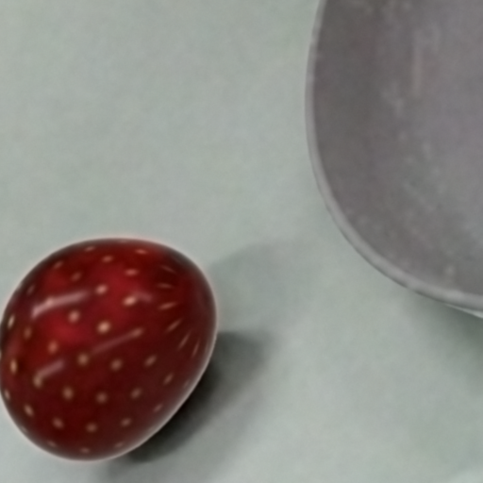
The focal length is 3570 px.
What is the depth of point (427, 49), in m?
0.689
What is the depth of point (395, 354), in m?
0.638
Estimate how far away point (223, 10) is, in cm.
78.2
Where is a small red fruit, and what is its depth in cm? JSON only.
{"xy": [115, 329], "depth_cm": 65.9}
